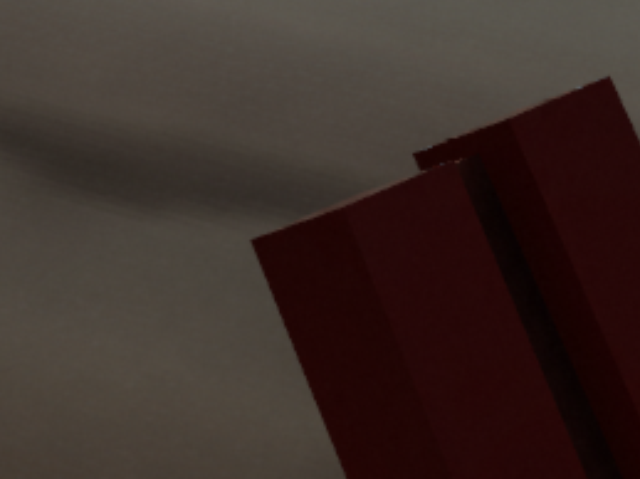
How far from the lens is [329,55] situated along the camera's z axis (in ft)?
1.565

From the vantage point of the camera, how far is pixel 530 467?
1.035ft

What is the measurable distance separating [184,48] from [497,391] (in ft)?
0.576

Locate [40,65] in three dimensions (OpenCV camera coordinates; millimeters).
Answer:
(-43, -27, 477)

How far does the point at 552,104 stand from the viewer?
326mm

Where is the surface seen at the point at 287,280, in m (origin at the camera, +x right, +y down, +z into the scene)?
(-0.003, 0.004, 0.321)

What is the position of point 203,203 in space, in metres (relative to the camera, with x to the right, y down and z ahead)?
(-0.017, -0.005, 0.443)

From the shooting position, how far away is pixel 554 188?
1.063ft

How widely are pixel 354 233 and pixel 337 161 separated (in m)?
0.143

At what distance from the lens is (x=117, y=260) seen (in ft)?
1.418

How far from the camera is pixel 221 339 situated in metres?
0.416

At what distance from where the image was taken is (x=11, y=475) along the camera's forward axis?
39.3cm

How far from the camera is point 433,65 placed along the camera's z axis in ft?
1.554

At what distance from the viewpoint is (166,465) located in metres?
0.394
